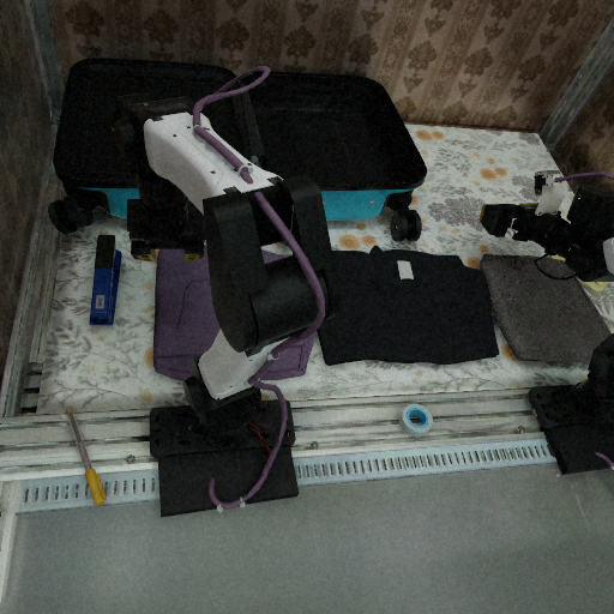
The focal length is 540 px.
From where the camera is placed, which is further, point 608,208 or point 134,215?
point 608,208

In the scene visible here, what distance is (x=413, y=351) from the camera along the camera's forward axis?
2.964ft

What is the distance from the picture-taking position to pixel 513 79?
1295 mm

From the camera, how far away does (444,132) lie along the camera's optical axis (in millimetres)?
1329

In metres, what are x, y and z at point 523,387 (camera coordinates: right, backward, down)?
(0.372, -0.929, 0.139)

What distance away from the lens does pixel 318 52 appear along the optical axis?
116.4cm

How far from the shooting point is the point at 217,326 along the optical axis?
0.869 metres

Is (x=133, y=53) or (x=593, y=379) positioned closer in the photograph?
(x=593, y=379)

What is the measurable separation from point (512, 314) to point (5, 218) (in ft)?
2.862

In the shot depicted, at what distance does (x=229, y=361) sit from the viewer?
552 millimetres

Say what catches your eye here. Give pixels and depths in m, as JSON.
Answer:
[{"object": "tape roll", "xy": [427, 426], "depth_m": 0.826}, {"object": "slender rod", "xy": [82, 447], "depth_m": 0.715}, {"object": "black folded cloth", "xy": [378, 313], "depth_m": 0.938}]

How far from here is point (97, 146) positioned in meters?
0.930

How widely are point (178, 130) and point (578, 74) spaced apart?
3.864 ft

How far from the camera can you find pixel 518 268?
1060mm

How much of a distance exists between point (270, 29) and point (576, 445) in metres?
0.970

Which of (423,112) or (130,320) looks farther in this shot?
(423,112)

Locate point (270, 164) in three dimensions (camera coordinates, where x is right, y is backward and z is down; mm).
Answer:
(-74, -1099, -289)

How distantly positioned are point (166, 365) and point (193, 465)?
0.540 feet
